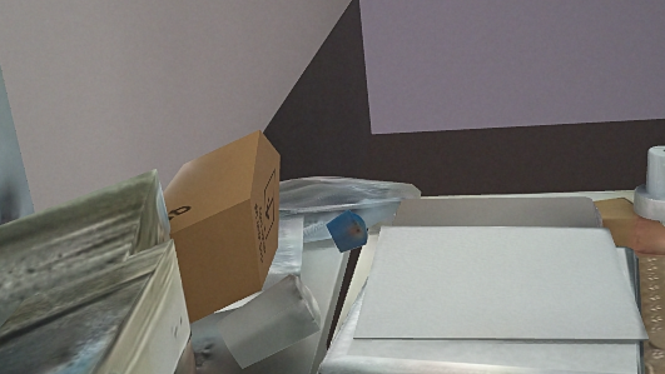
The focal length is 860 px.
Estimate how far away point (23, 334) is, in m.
0.546
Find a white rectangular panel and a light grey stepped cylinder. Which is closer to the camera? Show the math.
White rectangular panel: at (427, 302), depth ≈ 62.9 cm
Light grey stepped cylinder: at (663, 188), depth ≈ 98.2 cm
Depths: 62.9 < 98.2
Closer to the camera: white rectangular panel
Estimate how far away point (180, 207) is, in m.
0.732
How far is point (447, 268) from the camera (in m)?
0.676
